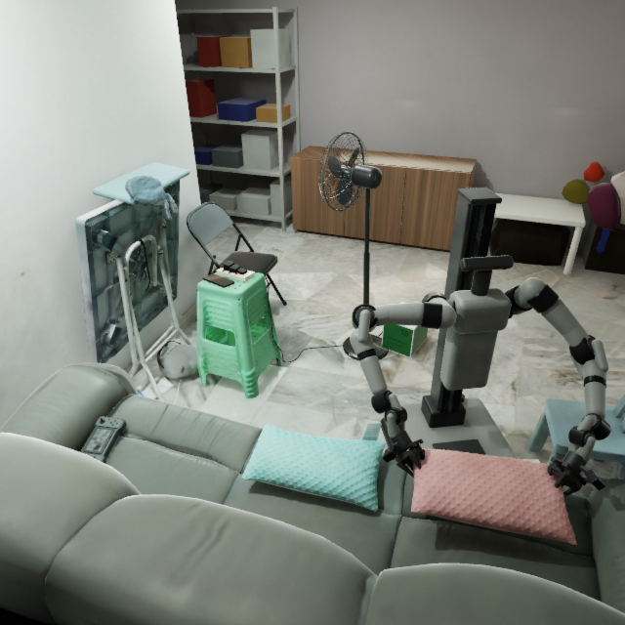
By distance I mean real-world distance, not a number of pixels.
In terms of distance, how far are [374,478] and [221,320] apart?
4.112ft

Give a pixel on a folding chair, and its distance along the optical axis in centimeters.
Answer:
(261, 265), 322.6 centimeters

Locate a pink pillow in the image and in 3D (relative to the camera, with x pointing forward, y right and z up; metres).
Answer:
[468,489], at (1.459, 0.446, -0.508)

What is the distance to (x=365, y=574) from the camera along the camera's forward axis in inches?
36.09

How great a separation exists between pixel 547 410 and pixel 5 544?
2.032 metres

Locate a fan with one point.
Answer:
(365,172)

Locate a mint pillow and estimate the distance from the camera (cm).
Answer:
(348,474), 161.0 cm

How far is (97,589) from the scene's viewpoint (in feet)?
2.841

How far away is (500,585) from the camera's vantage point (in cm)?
87.9

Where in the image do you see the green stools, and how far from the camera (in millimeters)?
[225,312], 2539 millimeters

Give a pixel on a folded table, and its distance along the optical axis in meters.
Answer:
(126, 284), 2.447 meters

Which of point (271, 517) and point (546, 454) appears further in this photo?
point (546, 454)

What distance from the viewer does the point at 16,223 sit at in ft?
6.619

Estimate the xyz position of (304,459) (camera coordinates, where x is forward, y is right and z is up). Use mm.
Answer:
(1654, -27, -477)

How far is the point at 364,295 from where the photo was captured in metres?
2.915

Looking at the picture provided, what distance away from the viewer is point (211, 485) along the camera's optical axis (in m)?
1.684

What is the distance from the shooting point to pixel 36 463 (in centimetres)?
107.5

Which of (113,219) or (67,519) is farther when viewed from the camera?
(113,219)

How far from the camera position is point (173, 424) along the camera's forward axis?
1.913 m

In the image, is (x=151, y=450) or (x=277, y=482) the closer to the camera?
(x=277, y=482)

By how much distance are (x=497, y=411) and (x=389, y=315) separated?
126.1 cm

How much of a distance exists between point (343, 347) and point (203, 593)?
229.9 centimetres

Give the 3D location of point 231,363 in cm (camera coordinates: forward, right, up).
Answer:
(265.0, -41.9, -26.7)
